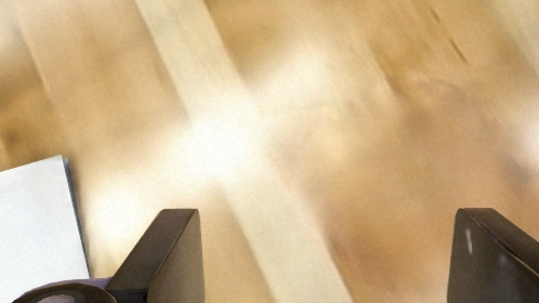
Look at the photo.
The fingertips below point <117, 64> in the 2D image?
Yes
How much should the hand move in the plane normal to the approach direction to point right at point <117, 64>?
80 mm left / 32 mm up
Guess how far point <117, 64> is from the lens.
About 217 mm
